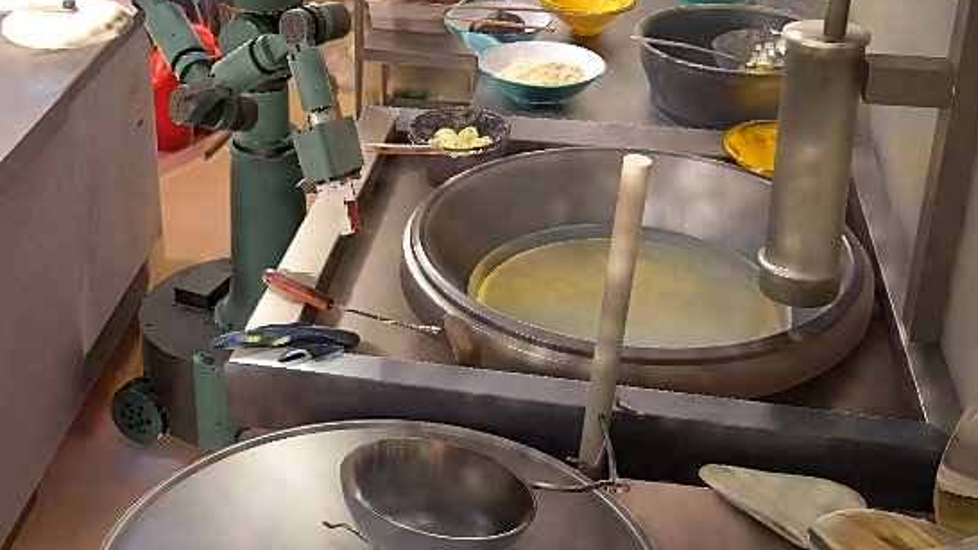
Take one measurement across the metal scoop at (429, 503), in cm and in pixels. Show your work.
Real span ≈ 21.4 cm
Edges: (346, 503), (536, 503)
Apparent span = 536 - 346 = 190 px
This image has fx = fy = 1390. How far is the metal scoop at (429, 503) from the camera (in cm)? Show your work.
Distance = focal length · real span / apparent span = 1390 · 21.4 / 190 = 156.6 cm
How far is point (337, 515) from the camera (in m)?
1.592
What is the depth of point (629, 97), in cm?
272.7
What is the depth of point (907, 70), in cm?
172.7
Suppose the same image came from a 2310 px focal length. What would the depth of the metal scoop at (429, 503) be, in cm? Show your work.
Distance = focal length · real span / apparent span = 2310 · 21.4 / 190 = 260.2 cm
